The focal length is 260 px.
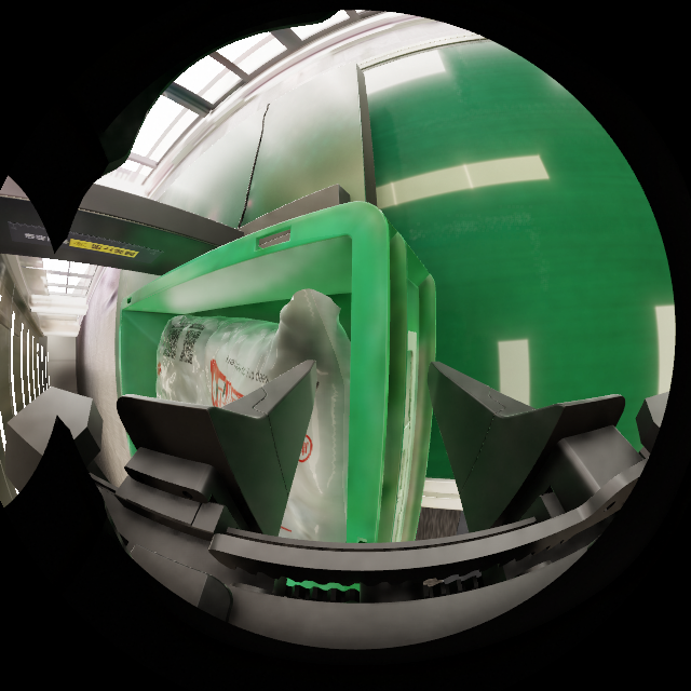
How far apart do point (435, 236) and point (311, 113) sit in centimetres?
29.0

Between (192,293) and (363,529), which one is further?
(192,293)

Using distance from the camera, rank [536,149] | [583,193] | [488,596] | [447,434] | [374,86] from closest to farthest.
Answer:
[488,596] → [447,434] → [583,193] → [536,149] → [374,86]

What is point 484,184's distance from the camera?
268 millimetres

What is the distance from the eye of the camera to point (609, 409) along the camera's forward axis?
0.120 ft

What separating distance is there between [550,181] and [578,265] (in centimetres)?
12.0

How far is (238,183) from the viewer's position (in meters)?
0.378

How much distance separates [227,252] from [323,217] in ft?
0.227

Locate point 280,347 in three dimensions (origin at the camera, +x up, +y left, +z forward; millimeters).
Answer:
(-1, 32, 124)

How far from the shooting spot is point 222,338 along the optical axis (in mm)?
215

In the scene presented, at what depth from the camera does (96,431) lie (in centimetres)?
3.2

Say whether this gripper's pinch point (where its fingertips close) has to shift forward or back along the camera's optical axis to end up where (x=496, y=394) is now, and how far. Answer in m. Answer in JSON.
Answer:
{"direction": "back", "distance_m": 0.042}

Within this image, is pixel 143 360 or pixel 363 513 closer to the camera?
pixel 363 513

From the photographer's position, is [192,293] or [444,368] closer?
[444,368]

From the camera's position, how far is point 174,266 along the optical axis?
0.300 m

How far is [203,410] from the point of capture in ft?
0.127

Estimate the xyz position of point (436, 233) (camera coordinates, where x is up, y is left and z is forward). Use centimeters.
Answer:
(14.6, -11.9, 30.5)

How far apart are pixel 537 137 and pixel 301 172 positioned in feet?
1.162

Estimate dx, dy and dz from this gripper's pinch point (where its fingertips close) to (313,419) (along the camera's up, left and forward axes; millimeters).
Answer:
(-26, 28, 16)

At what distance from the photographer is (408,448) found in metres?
0.169

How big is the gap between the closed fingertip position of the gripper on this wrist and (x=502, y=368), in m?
0.231

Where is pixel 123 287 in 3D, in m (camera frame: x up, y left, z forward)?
(0.233, 0.895, 0.766)

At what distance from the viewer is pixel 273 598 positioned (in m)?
0.015

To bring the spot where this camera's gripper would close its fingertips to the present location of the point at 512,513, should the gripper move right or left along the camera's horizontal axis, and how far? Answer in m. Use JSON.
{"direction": "right", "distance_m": 0.033}

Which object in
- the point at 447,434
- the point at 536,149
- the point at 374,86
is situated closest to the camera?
the point at 447,434

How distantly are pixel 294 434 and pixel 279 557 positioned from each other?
0.056 m

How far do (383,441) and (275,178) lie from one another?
0.392 m
